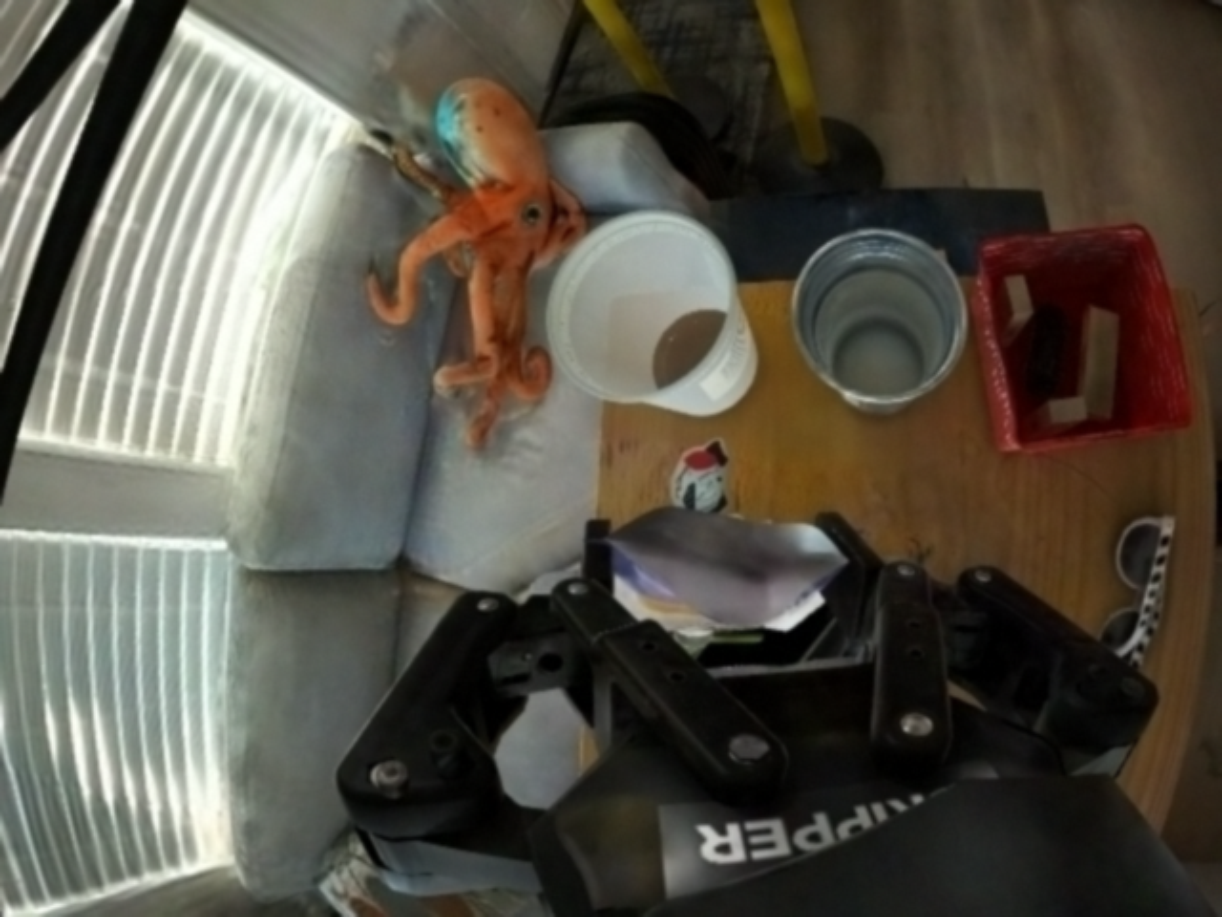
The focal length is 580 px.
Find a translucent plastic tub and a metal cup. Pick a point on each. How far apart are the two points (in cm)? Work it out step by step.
Translucent plastic tub: pixel (690, 354), depth: about 45.3 cm
Metal cup: pixel (860, 342), depth: about 39.6 cm
Offset across the image: about 12.0 cm
Depth offset = 45.3 - 39.6 = 5.7 cm
Distance = sqrt(offset across the image^2 + depth offset^2) = sqrt(12.0^2 + 5.7^2) = 13.3 cm
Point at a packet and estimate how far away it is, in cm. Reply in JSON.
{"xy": [737, 575], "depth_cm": 14.1}
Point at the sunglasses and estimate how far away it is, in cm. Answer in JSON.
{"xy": [1135, 556], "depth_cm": 28.6}
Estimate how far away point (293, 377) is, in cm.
97.3
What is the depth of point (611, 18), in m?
1.125
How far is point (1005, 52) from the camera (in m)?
1.127
